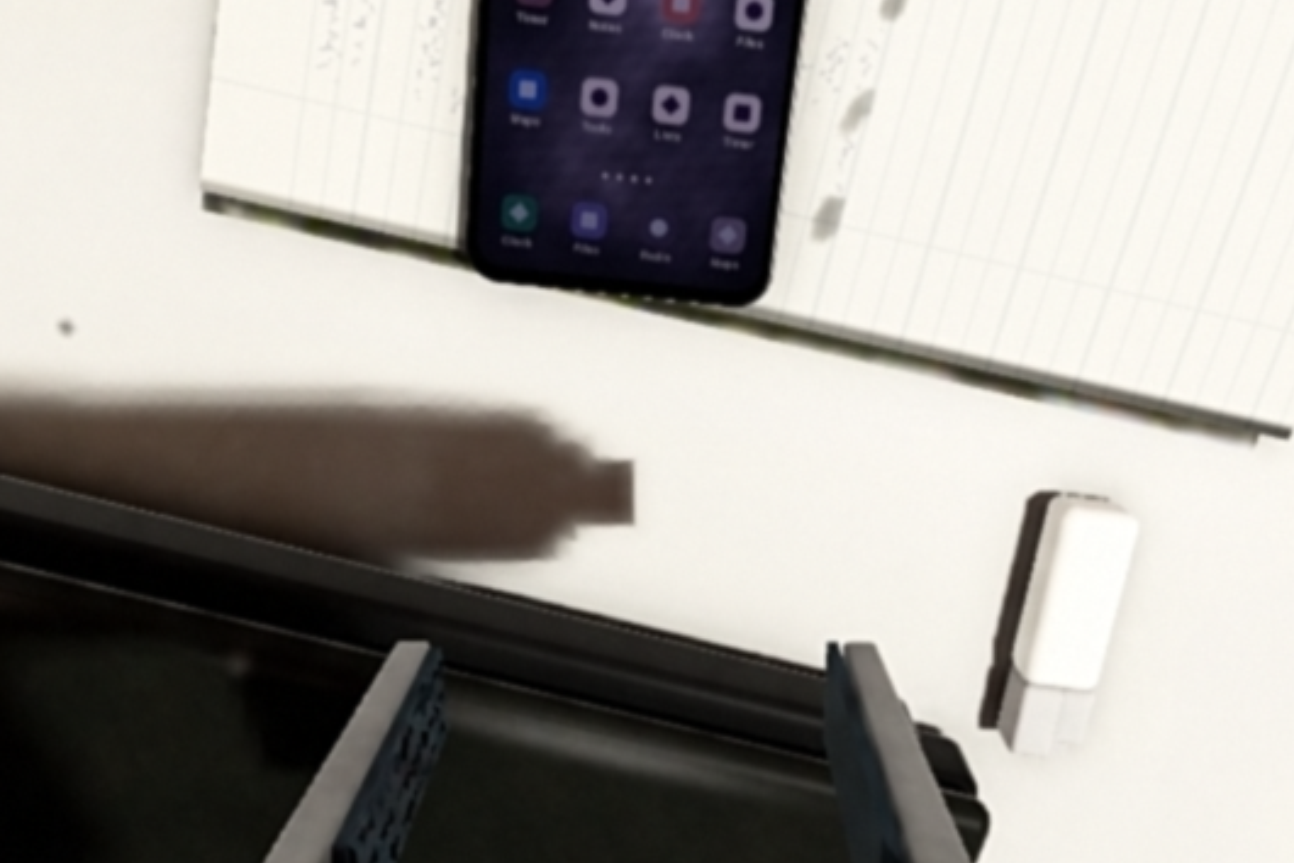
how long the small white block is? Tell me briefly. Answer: About 7.7 centimetres.
